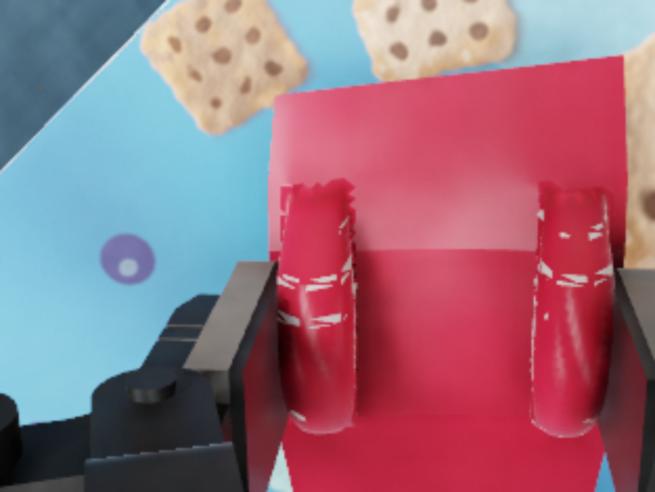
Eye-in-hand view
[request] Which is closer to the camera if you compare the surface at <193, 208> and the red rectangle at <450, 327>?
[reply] the red rectangle at <450, 327>
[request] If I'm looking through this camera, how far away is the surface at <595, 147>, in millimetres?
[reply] ~150 mm
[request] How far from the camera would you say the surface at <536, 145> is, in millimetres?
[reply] ~151 mm
